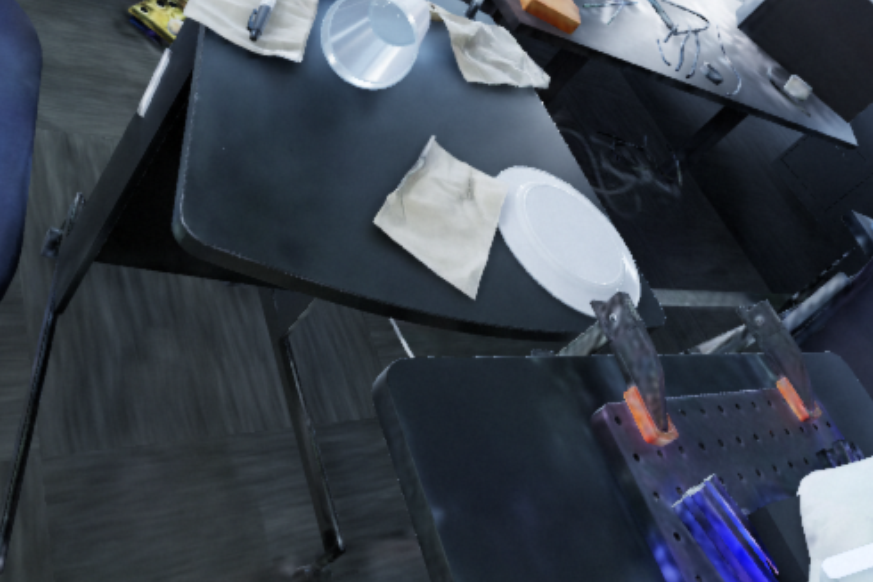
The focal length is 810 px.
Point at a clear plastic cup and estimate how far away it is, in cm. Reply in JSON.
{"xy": [387, 22], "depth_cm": 85.0}
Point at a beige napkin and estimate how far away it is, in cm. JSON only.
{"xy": [435, 214], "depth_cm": 70.4}
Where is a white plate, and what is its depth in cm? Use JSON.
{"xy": [567, 267], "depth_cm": 75.8}
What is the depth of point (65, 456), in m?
1.09
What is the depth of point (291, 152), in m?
0.65
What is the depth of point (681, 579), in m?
0.47
